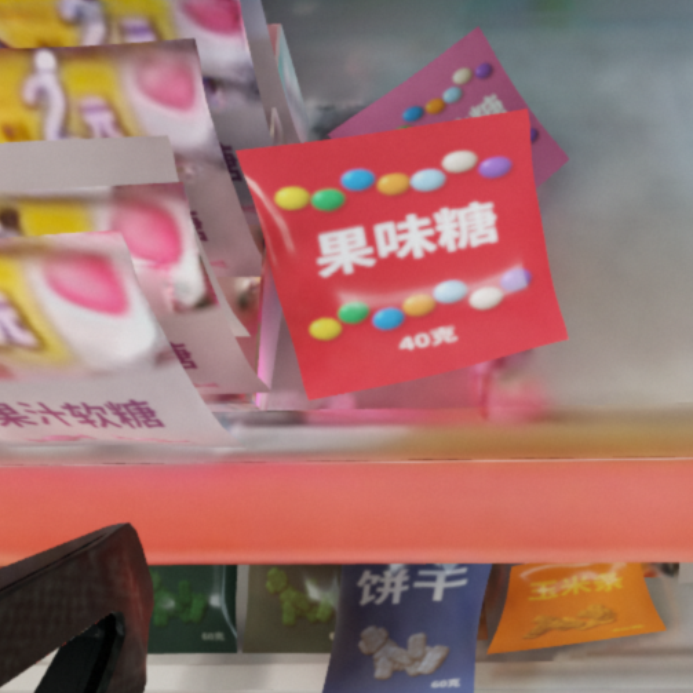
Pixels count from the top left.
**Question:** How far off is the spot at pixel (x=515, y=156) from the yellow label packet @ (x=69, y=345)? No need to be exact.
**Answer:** Looks like 6in.

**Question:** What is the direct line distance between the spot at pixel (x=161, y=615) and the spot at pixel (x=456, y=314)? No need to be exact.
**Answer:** That's roughly 18in.

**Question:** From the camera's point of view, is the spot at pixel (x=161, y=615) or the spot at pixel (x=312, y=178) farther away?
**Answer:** The spot at pixel (x=161, y=615), I'd say.

